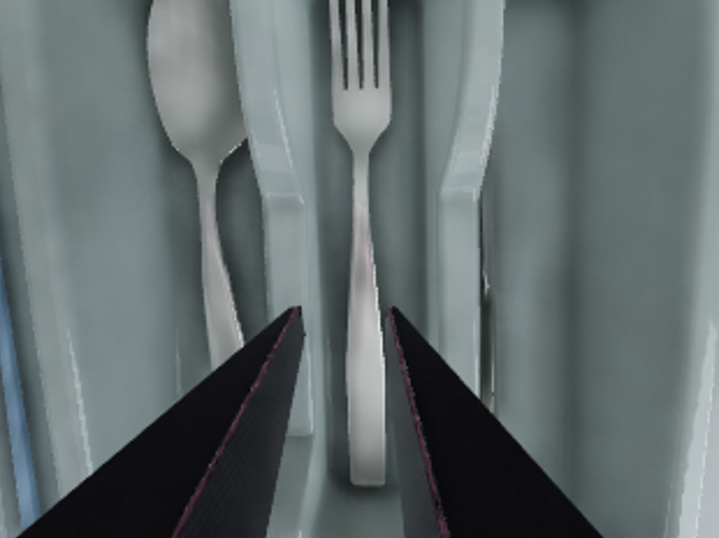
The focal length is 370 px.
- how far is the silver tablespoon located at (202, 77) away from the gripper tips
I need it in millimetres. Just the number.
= 121
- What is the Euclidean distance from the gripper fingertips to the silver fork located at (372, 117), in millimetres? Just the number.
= 91
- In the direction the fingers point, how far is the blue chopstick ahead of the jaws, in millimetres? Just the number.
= 13
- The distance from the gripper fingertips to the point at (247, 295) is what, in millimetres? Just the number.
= 80
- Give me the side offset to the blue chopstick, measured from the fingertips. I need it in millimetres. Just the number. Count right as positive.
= -144
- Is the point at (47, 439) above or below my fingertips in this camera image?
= below
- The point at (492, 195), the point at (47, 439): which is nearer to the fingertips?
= point at (492, 195)
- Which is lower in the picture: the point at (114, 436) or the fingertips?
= the point at (114, 436)
